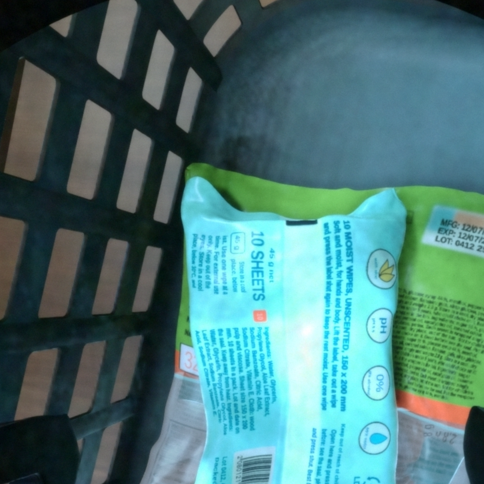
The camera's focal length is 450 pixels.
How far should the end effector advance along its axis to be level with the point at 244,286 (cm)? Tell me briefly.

5.1 cm forward.

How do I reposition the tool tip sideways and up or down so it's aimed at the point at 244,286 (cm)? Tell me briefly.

0.8 cm to the left and 2.5 cm up, roughly.

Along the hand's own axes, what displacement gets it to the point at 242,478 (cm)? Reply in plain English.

1.0 cm to the left, 4.2 cm down and 4.8 cm forward, gripper frame.

